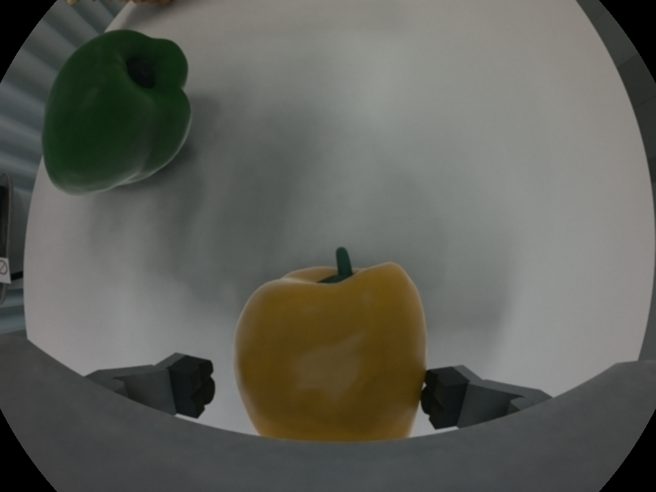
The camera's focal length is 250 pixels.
the yellow pepper at pixel (300, 378) camera distance: 5.9 centimeters.
farthest of the point at (306, 164) and the green pepper at pixel (102, 135): The point at (306, 164).
the point at (505, 427) depth from viewpoint: 2.8 centimeters.
